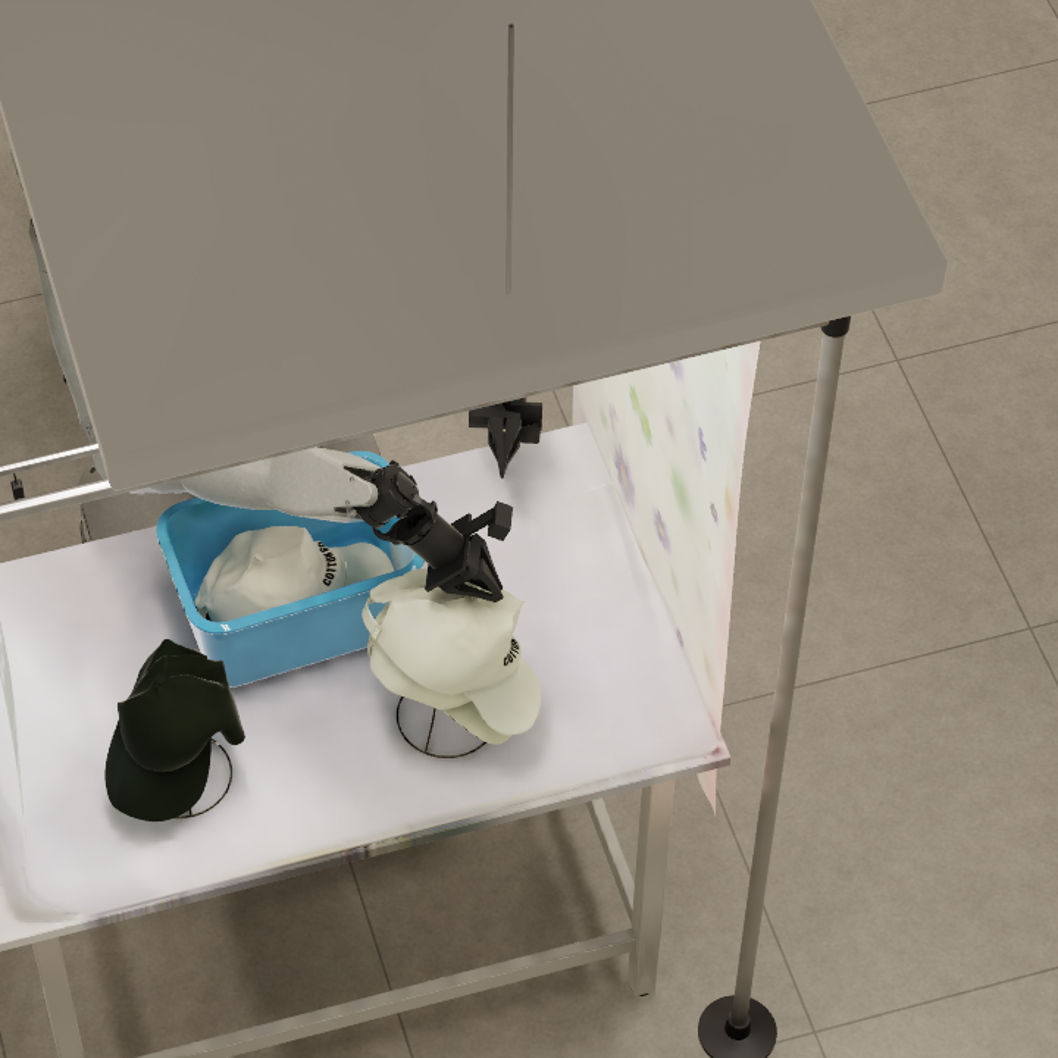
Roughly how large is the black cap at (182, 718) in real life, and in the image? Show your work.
Physical size ≈ 24.5 cm
Opposite edges: (121, 812), (221, 660)
Apparent size = √((221 − 121)² + (812 − 660)²) = 182 px
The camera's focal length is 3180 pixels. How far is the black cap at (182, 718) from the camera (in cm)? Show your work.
Distance = focal length × physical size / apparent size = 3180 × 24.5 / 182 = 428.1 cm
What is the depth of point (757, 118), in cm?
231.9
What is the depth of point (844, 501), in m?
5.432
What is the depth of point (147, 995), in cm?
493.0
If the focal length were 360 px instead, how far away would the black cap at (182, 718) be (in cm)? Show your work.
Distance = focal length × physical size / apparent size = 360 × 24.5 / 182 = 48.5 cm
